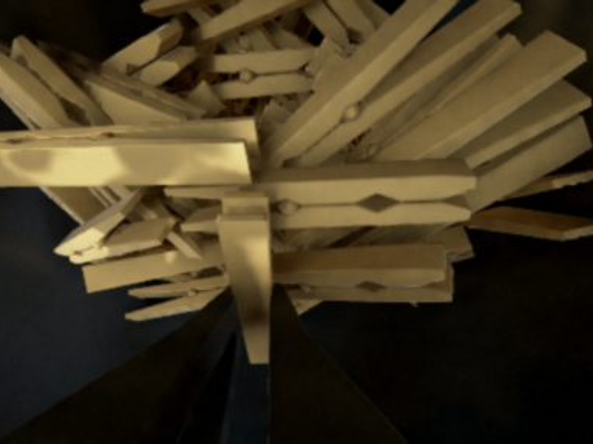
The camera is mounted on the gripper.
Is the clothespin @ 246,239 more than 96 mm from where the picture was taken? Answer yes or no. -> no
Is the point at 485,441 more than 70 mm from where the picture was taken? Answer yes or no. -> yes
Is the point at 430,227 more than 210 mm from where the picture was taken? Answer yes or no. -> no
